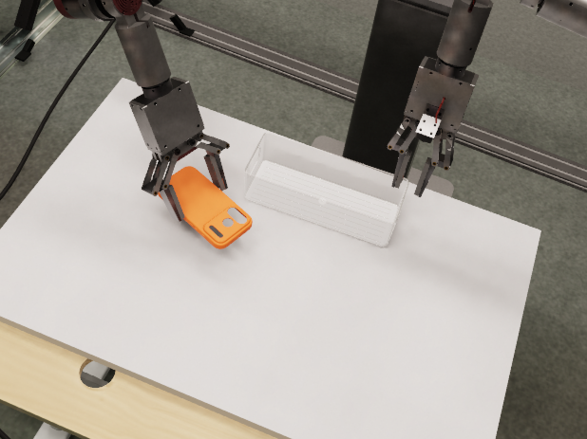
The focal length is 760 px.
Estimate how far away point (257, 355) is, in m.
1.096
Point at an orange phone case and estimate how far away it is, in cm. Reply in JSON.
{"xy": [204, 203], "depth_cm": 117.7}
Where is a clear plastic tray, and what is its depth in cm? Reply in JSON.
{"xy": [365, 206], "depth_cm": 128.3}
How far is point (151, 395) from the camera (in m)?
1.062
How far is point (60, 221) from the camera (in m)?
1.197
